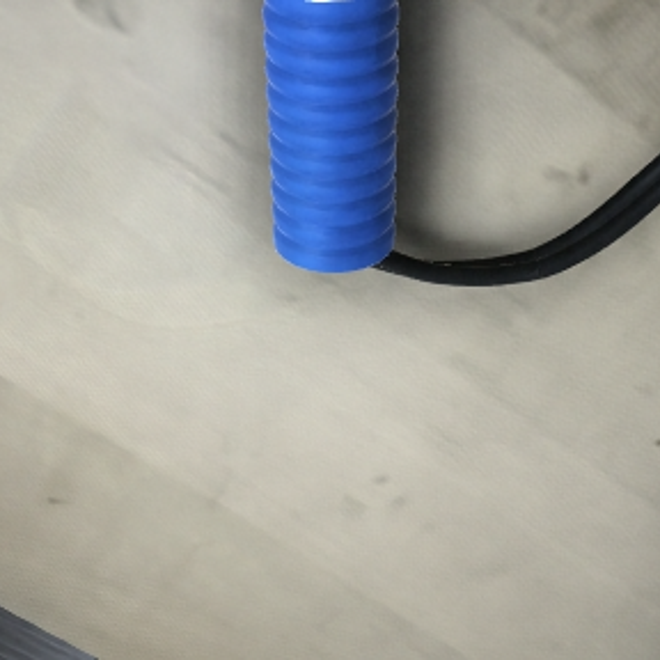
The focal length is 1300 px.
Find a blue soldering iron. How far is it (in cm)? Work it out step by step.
Position in the image: (340, 115)
Edge pixels: (268, 136), (395, 136)
Apparent size = 395 − 268 = 127 px
Real size ≈ 1.6 cm
Distance = focal length × real size / apparent size = 1300 × 1.6 / 127 = 16.4 cm
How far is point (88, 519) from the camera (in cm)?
21.7
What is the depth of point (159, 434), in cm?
20.7
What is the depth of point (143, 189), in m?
0.184
